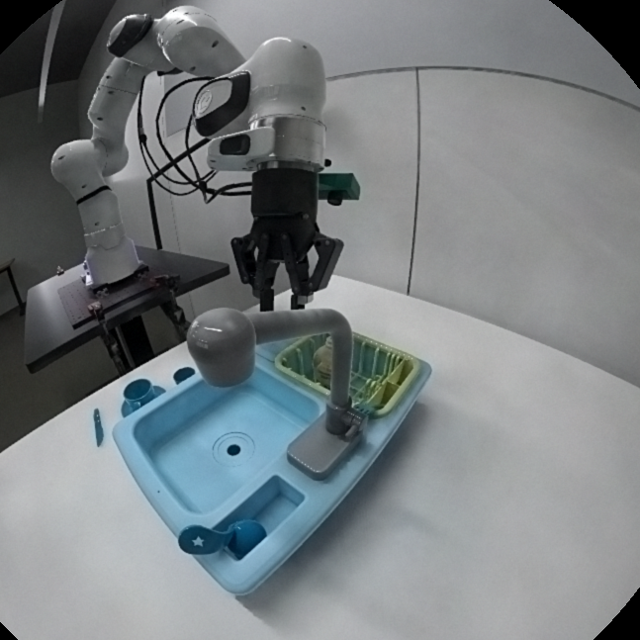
The scene depth at the yellow toy plate rack at <384, 395> is 15.0 in.
A straight line from the yellow toy plate rack at <384, 395> to point <220, 539> would be 10.9 in long.
The estimated distance from the light blue toy sink at <190, 435> to the blue utensil at <233, 539> is 7.8 in.
Relative to the camera, the light blue toy sink at <190, 435> sits at a depth of 13.9 in.
In camera coordinates, point <540, 392> has a depth of 18.4 in.
The blue utensil at <233, 539> has a depth from the camera of 7.6 in.
distance from point <154, 282> to point <30, 422> is roughly 61.6 in
The distance between the lens and point <154, 282> is 24.3 in.
